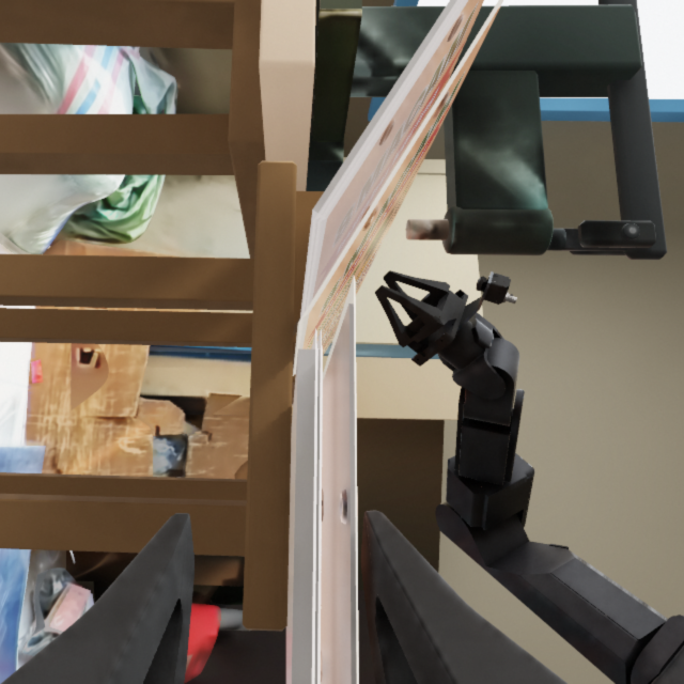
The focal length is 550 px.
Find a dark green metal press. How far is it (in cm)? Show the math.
Location: (513, 192)
Endpoints: (443, 129), (653, 129)
Apparent span = 653 − 443 = 210 px
Real span ≈ 17.6 cm
Distance = focal length × real span ÷ apparent span = 550 × 17.6 ÷ 210 = 46.1 cm
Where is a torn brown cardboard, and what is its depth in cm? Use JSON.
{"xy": [218, 431], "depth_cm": 155.5}
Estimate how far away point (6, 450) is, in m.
1.172
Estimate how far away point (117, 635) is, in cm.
6.6
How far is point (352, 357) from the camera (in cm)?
10.8
